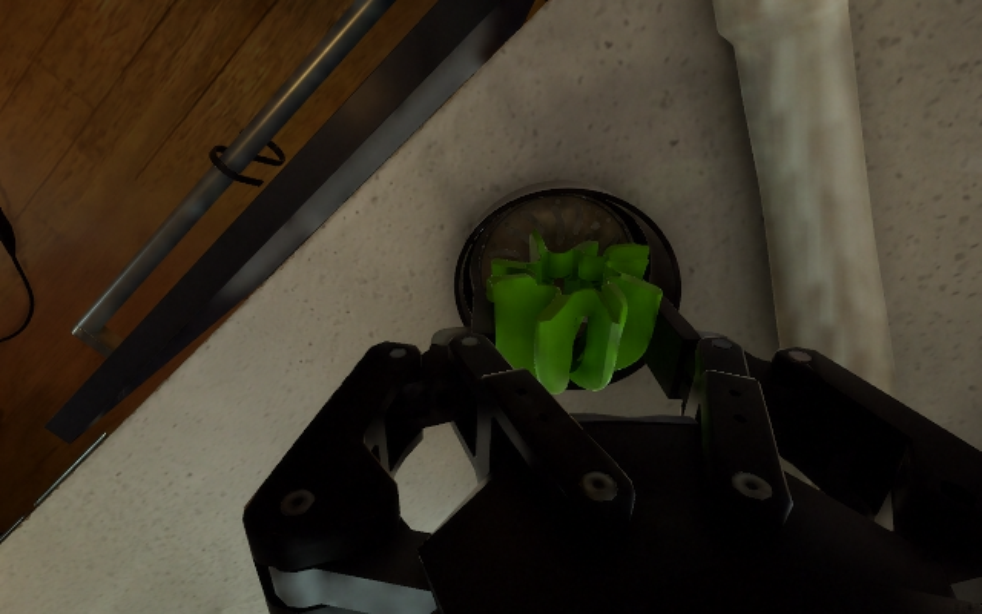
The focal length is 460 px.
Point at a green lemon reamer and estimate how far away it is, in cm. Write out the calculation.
Position in the image: (632, 310)
Opposite edges: (494, 304), (653, 326)
Size in the image = √((653 − 494)² + (326 − 304)²) = 161 px
True size ≈ 5.4 cm
Depth = focal length × true size / size in the image = 460 × 5.4 / 161 = 15.4 cm
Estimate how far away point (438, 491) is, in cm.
27.2
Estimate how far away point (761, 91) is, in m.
0.161
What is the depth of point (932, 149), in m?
0.194
